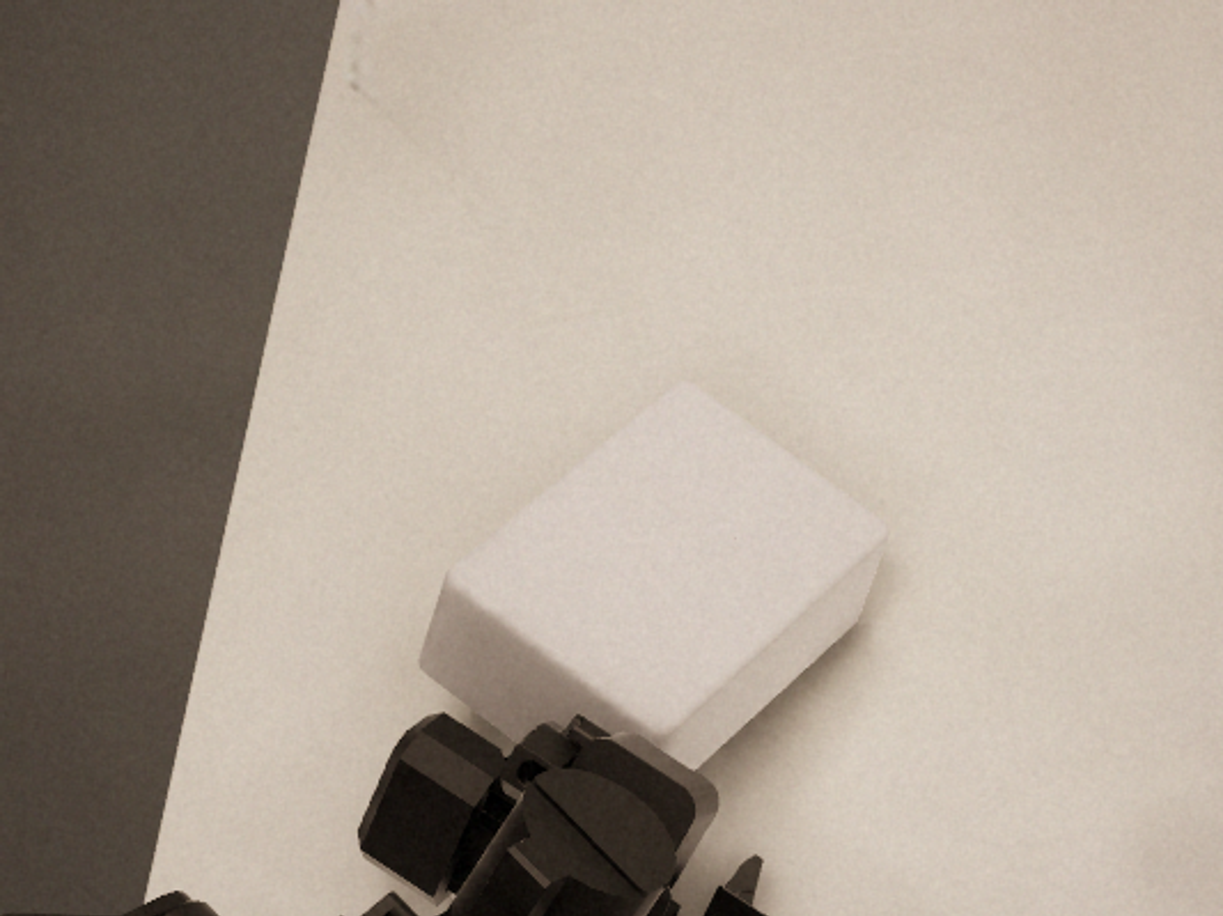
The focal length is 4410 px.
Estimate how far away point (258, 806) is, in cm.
168.8
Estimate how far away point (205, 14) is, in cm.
272.3
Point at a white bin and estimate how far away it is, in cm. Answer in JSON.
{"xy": [655, 556], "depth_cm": 165.1}
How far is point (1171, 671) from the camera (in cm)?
172.4
